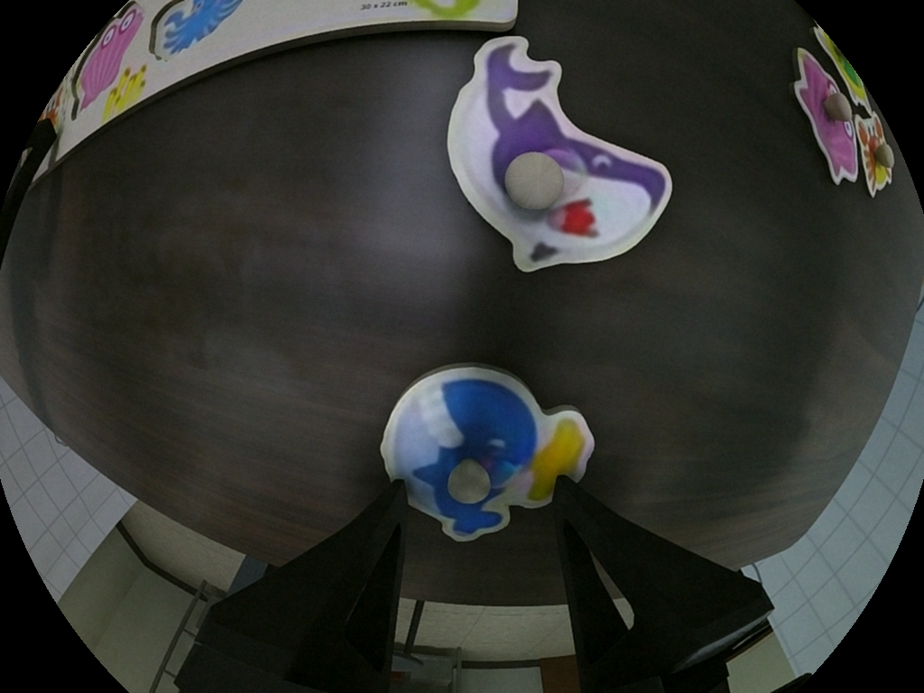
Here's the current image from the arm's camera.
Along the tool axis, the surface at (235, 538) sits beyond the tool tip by 0.6 cm.
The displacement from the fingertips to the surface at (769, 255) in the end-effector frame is 10.2 cm to the right, 8.5 cm up and 0.5 cm forward.
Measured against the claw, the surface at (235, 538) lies left.
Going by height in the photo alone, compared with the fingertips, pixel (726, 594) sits lower.
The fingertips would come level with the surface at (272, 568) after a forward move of 5.7 cm.
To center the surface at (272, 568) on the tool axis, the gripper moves 18.5 cm to the left and 19.2 cm down.
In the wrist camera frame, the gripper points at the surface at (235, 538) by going down.
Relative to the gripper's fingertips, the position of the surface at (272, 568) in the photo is lower.
